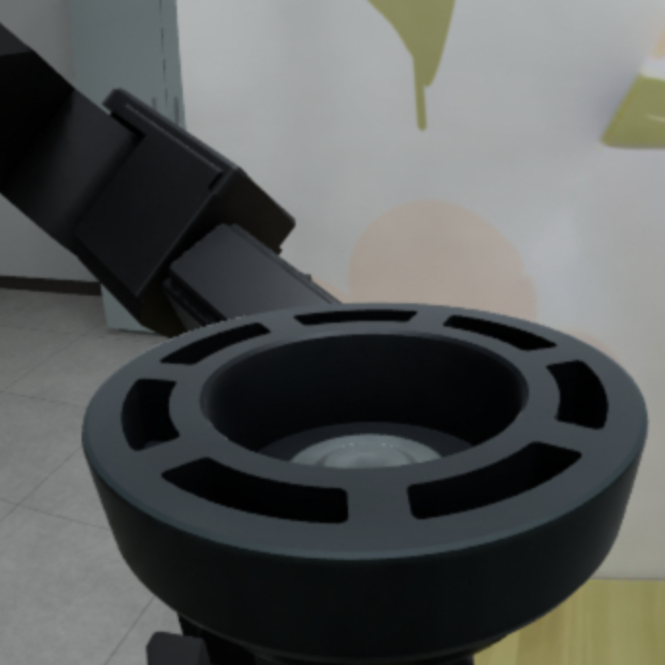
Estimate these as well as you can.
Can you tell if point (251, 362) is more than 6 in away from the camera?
Nope.

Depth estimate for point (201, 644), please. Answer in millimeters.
212 mm.

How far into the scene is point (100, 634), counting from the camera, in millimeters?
1488 mm.

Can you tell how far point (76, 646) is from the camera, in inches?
57.1 in.

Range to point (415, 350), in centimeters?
8.9 cm.

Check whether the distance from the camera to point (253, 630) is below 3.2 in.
Yep.

